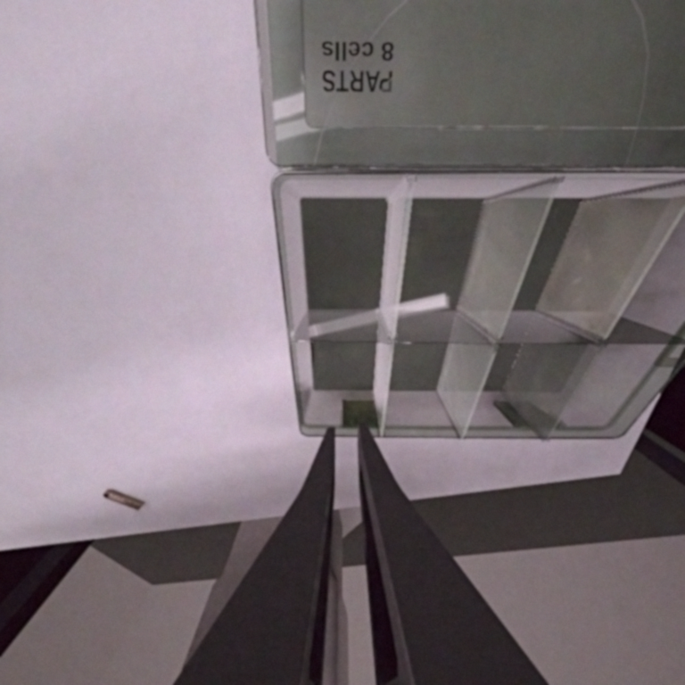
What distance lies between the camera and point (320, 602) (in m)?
0.065

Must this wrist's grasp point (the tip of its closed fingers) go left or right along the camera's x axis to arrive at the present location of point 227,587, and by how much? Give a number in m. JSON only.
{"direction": "left", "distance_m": 0.164}

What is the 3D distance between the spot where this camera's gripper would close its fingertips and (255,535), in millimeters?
414

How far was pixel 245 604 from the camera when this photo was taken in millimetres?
38

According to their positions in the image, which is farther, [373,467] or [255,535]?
[255,535]

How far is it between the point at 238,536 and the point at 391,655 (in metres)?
0.433

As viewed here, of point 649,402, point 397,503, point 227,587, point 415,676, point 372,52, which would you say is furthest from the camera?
point 227,587

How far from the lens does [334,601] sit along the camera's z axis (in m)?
0.292

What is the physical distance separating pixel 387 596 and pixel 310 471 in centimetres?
3.3

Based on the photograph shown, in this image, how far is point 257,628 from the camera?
0.115 feet

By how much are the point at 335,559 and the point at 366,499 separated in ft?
1.359

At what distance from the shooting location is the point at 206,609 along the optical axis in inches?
11.71

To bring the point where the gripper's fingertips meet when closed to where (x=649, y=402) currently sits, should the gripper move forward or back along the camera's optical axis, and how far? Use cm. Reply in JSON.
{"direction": "forward", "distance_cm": 2.2}

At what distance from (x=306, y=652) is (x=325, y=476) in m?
0.033

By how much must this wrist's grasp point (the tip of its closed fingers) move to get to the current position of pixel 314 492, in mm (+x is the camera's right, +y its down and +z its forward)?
(-9, 1, -37)

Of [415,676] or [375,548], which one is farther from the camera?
[375,548]

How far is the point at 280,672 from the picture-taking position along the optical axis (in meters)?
0.031

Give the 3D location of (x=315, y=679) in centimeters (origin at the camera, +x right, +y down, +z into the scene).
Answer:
(-0.7, 8.6, 5.6)

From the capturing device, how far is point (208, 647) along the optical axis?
33mm

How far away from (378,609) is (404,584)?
0.042 m

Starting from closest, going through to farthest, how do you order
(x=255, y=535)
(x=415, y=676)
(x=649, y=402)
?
(x=415, y=676)
(x=649, y=402)
(x=255, y=535)

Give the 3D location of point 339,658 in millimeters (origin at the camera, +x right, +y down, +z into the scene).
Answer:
(-4, 382, 268)

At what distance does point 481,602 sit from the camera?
0.036 metres

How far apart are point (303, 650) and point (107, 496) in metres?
0.325

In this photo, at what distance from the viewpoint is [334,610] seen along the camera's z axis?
28.6cm

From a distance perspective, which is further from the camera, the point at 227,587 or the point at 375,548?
the point at 227,587

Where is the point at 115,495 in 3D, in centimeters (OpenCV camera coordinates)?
(-23.0, 15.5, 22.5)
